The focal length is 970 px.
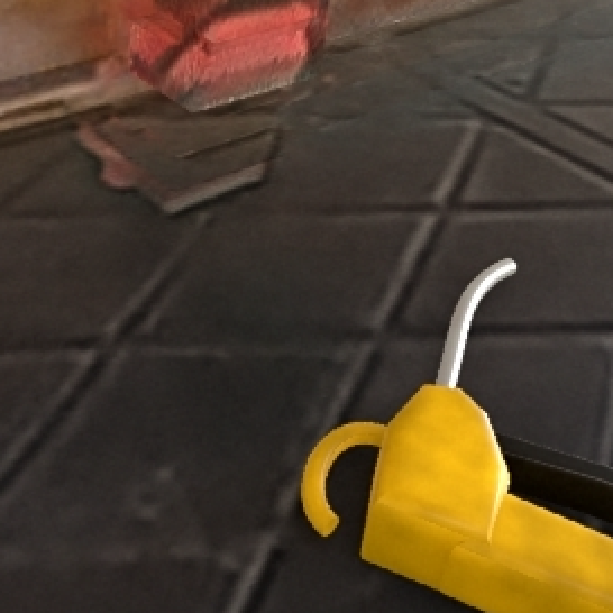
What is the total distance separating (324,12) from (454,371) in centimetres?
15.6

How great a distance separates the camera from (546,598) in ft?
0.857

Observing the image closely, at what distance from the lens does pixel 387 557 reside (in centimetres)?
28.2

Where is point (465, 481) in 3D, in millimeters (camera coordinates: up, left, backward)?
(-50, -45, -278)

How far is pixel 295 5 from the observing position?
0.365 m

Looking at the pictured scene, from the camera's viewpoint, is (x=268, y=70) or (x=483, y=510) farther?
(x=268, y=70)

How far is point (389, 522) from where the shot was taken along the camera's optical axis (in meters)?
0.273

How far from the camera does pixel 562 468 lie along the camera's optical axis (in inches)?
11.78

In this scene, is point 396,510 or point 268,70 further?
point 268,70

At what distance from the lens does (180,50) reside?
0.365 meters

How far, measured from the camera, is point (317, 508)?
280 mm

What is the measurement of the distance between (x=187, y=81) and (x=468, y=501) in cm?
19.2

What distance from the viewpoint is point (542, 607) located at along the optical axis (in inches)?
10.38

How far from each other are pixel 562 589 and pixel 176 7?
0.786 feet

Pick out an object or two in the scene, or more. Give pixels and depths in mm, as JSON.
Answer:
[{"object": "yellow air blow gun", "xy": [441, 490], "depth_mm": 274}]

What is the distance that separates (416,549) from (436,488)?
1.8 cm

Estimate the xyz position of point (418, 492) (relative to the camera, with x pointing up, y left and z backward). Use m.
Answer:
(-0.053, -0.031, -0.272)
